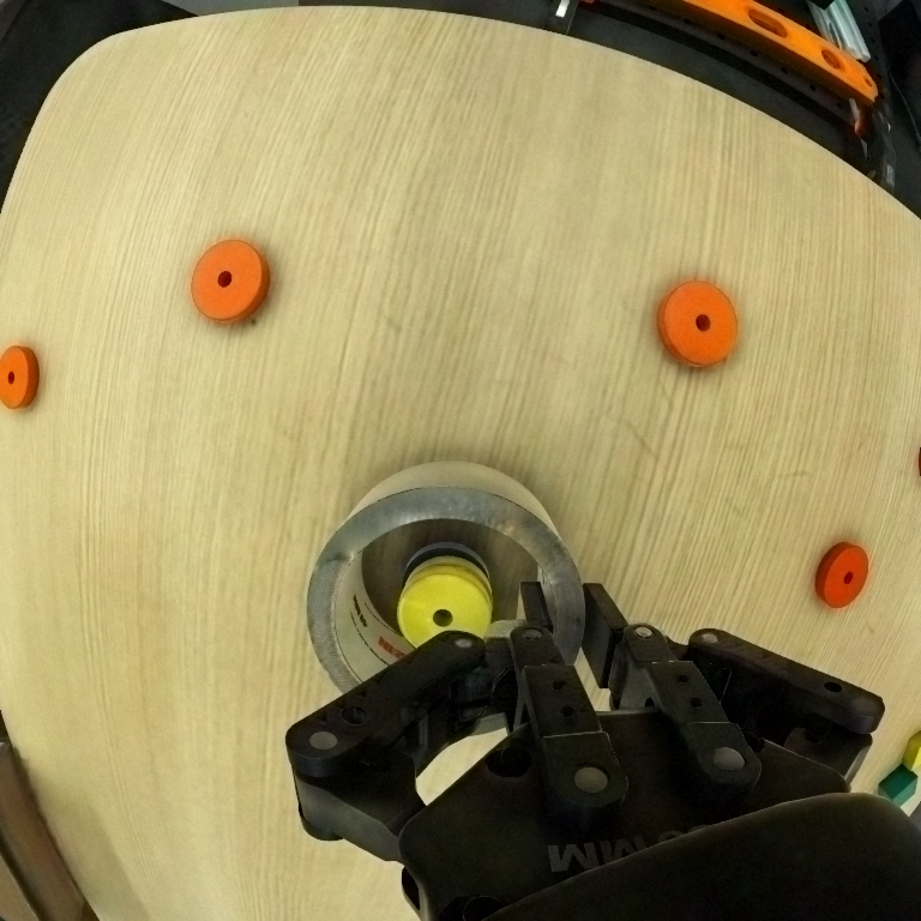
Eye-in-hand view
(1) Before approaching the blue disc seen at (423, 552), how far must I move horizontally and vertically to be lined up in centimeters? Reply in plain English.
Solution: Move 5.1 cm left and 1.0 cm up to align with the blue disc seen at (423, 552).
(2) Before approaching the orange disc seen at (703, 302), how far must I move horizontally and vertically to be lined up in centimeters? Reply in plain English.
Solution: Move 6.7 cm right and 11.6 cm up to align with the orange disc seen at (703, 302).
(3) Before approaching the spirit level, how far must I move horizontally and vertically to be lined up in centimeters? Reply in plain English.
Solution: Move 16.8 cm right and 32.5 cm up to align with the spirit level.
